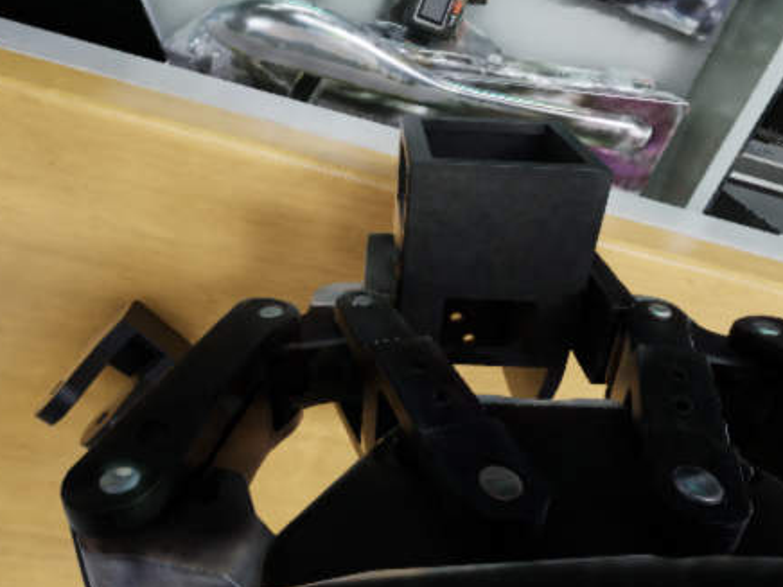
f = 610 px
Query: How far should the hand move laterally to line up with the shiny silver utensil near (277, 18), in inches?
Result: left 2.8
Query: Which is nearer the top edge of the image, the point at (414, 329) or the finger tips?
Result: the finger tips
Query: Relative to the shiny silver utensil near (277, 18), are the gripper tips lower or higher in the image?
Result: lower
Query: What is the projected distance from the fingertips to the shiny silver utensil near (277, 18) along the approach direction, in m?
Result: 0.154
